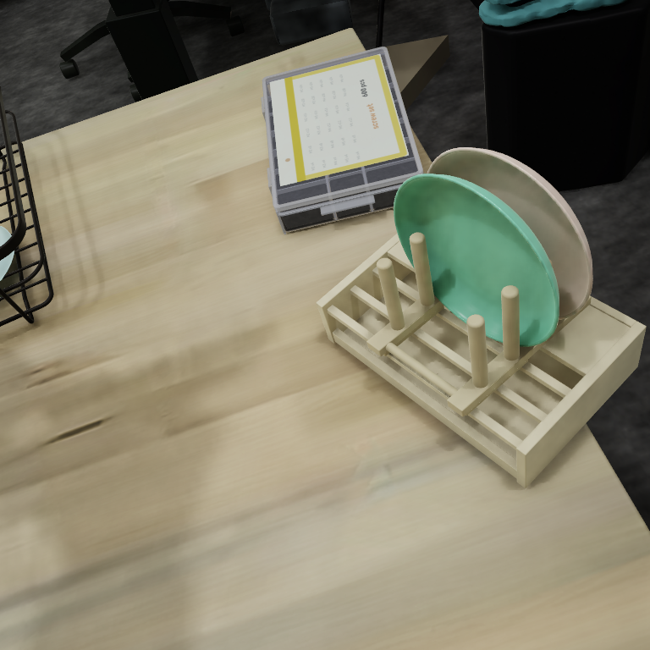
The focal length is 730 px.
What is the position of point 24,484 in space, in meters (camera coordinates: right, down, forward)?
(-0.219, 0.116, 0.532)

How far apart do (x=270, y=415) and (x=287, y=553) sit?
10.3cm

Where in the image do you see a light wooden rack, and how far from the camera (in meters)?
[404, 326], 0.480 meters

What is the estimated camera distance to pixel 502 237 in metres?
0.409

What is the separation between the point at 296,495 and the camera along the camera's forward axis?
0.480 meters

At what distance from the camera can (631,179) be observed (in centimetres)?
173.9

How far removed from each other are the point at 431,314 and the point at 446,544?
0.486 ft

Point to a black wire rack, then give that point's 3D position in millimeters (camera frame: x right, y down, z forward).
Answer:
(28, 314), at (-259, -9, 635)

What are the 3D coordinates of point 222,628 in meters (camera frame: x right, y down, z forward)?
(-0.062, 0.182, 0.437)

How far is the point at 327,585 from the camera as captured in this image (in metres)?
0.440

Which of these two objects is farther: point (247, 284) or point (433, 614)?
point (247, 284)

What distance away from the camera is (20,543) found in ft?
1.648

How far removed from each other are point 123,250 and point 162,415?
194mm

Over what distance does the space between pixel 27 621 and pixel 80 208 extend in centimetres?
39.9

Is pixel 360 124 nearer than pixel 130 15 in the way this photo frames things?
Yes

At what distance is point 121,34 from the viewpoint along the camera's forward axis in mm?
1657

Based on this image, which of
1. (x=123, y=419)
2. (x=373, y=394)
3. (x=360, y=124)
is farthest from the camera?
(x=360, y=124)

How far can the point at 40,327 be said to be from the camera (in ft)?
2.064

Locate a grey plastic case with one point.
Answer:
[354,140]

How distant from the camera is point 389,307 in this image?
1.512 feet
